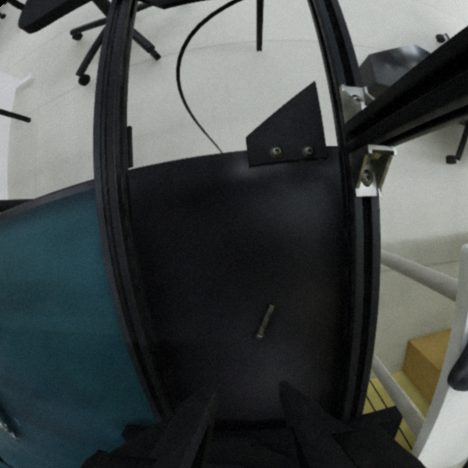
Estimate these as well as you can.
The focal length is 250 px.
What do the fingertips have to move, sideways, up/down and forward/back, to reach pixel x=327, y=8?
right: 2 in, up: 9 in, forward: 4 in
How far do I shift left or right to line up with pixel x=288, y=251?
right: 1 in
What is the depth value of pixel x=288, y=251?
7 in
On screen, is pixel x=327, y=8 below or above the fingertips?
above
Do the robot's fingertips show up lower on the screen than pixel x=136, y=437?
no
